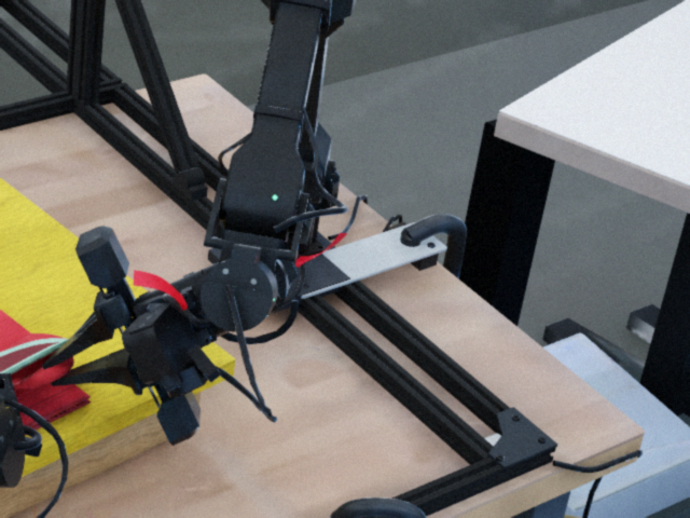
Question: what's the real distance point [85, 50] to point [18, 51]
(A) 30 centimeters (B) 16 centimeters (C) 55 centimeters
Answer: B

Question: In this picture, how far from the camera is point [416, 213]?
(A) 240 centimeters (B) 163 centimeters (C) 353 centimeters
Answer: C

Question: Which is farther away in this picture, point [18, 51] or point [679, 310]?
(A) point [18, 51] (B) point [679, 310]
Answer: B

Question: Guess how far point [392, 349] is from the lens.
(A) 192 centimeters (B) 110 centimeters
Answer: A

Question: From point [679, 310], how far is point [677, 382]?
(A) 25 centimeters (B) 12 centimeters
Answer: B

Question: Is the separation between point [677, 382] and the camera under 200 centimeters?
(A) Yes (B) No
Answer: B

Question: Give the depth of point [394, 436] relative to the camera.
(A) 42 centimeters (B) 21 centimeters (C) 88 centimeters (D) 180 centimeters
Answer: D

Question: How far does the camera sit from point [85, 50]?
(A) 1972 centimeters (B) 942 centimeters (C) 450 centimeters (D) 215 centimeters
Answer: D

